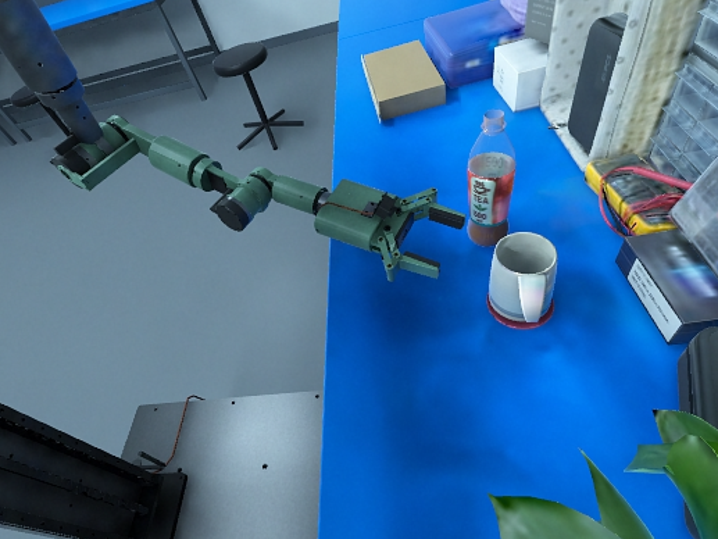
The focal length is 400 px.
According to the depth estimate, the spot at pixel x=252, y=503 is 89 cm from the camera.
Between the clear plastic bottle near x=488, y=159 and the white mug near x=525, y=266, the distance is 17 cm.
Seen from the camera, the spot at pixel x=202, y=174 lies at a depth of 65 cm.
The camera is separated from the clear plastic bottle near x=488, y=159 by 55 cm.
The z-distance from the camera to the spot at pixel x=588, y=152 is 76 cm.
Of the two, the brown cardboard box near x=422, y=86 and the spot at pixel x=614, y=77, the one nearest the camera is the spot at pixel x=614, y=77.
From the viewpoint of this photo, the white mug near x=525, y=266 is 61 cm away.
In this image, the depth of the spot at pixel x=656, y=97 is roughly 63 cm.
